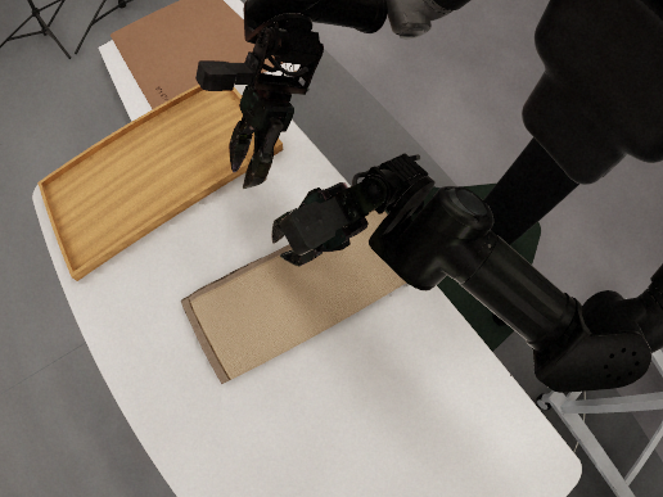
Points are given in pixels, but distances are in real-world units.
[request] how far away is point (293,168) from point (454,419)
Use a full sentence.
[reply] The direct distance between point (454,419) and point (293,168) works out to 567 millimetres.
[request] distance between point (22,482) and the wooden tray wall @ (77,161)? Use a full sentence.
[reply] The wooden tray wall @ (77,161) lies at a distance from point (22,482) of about 1436 millimetres.
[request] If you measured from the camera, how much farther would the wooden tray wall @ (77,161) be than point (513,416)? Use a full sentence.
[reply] Along the optical axis, the wooden tray wall @ (77,161) is offset behind point (513,416) by 103 millimetres.
